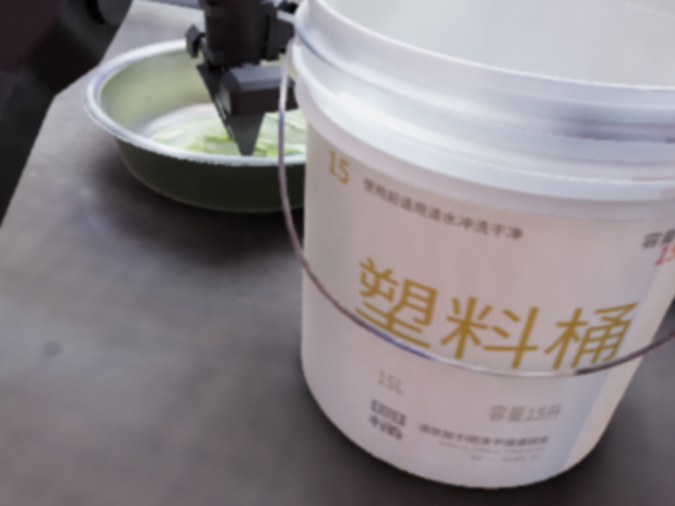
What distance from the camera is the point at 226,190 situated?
26.77 inches

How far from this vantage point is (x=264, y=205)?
699mm

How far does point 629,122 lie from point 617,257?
0.261 ft

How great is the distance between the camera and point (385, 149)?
358mm

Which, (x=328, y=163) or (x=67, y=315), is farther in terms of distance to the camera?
(x=67, y=315)

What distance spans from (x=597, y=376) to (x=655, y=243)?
0.101 m

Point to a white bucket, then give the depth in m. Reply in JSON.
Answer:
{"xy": [463, 329], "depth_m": 0.394}

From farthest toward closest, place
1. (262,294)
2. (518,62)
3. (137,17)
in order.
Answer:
(137,17)
(262,294)
(518,62)

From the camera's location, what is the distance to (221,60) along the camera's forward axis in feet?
2.020

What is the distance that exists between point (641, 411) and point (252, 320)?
32.0cm

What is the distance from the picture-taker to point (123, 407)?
1.657 feet

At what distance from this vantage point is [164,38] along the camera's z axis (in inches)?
45.91

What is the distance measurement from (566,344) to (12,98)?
0.323 m

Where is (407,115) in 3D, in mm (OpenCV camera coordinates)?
(34, -67, 340)

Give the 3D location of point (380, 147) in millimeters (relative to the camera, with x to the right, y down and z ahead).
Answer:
(22, -54, 360)

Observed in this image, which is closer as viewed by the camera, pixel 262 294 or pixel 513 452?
pixel 513 452

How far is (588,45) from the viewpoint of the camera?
0.534 meters

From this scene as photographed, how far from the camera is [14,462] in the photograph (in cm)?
45.9
